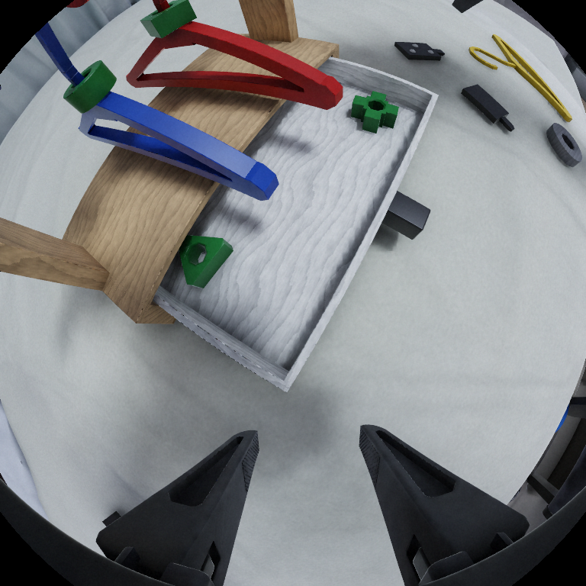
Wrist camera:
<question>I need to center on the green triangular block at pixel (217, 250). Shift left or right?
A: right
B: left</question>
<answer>B</answer>
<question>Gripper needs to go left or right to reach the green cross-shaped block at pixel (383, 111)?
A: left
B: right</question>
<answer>B</answer>
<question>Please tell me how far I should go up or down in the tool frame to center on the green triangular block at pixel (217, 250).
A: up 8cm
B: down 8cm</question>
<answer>A</answer>
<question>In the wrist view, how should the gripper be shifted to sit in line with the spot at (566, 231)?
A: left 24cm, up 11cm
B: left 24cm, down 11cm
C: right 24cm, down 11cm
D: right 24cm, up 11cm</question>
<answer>D</answer>
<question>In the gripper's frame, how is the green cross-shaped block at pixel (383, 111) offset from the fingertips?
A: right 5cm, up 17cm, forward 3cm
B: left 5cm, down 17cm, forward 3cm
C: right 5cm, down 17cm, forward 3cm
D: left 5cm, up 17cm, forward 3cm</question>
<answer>A</answer>
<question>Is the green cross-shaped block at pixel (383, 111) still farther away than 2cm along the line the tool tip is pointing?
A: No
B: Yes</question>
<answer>B</answer>
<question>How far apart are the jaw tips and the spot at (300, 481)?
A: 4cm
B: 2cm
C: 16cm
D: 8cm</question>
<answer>D</answer>
